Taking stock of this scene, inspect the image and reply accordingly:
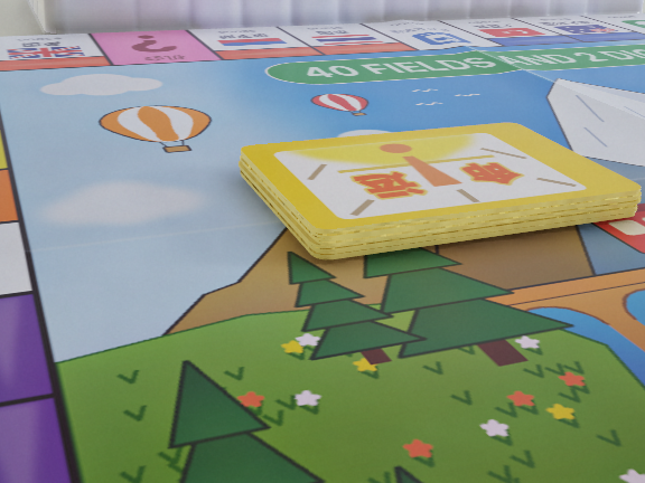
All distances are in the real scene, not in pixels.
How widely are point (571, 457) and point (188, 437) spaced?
0.153 feet

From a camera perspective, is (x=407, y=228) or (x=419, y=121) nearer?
(x=407, y=228)

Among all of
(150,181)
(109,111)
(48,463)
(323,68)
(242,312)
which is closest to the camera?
(48,463)

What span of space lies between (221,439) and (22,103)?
0.16 m

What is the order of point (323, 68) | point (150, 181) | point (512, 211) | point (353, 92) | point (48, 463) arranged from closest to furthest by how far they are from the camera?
1. point (48, 463)
2. point (512, 211)
3. point (150, 181)
4. point (353, 92)
5. point (323, 68)

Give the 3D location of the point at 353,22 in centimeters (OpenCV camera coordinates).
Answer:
(1.3, -9.1, 36.3)

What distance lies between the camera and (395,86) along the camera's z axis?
0.879 ft

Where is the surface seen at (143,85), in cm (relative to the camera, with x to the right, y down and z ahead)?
(-5.3, -4.6, 25.8)

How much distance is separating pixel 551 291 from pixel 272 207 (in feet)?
0.18

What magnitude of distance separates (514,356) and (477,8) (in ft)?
0.93

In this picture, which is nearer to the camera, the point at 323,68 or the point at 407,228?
the point at 407,228

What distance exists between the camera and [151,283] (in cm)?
14.3

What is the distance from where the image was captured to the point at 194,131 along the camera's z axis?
219mm

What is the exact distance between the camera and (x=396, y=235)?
0.507ft

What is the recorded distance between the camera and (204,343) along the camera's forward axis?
0.416ft

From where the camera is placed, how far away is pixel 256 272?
0.487 ft

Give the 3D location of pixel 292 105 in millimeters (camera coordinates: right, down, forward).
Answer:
(-8, -38, 244)

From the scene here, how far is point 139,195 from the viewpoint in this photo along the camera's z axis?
179 millimetres

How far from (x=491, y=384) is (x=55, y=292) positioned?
69mm

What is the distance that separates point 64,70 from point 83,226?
123 millimetres

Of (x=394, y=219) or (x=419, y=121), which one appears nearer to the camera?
(x=394, y=219)

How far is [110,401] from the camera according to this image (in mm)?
113

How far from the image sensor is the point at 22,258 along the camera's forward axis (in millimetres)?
149
